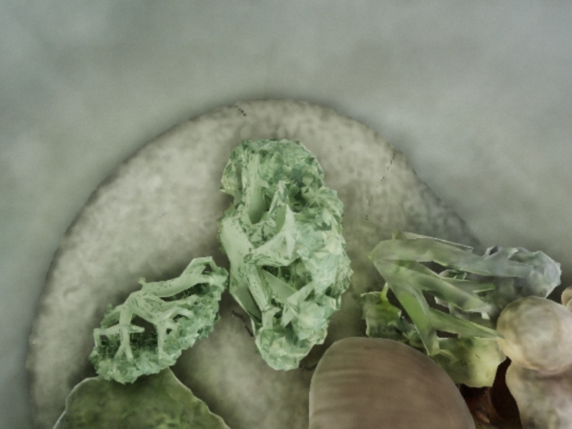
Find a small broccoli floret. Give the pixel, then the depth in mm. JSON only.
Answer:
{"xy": [140, 352], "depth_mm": 109}

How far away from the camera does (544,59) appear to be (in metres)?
0.108

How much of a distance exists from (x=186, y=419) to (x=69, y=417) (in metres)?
0.030

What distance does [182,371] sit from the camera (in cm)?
13.0

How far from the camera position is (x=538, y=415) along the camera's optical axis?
0.111m

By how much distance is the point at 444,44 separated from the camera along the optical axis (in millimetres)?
116

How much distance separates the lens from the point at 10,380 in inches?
4.59

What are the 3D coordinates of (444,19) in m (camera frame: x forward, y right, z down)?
(0.108, 0.041, -0.050)

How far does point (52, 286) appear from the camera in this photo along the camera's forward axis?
0.127 meters

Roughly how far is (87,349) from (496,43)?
0.146 meters

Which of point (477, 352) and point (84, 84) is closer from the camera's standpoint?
point (84, 84)

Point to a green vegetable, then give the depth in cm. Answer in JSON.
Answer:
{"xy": [282, 215], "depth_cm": 11.1}

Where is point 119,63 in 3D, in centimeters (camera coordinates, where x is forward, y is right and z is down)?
(9.7, -4.0, -3.6)

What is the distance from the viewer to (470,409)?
0.123m

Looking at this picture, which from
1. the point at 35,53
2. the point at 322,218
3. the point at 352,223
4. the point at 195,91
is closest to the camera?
the point at 35,53

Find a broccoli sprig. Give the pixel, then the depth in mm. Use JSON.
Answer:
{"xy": [463, 364], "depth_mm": 121}

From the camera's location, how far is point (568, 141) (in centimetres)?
12.3

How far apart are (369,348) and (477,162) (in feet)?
0.265

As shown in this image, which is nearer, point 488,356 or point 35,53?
point 35,53

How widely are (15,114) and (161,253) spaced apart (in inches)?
2.46
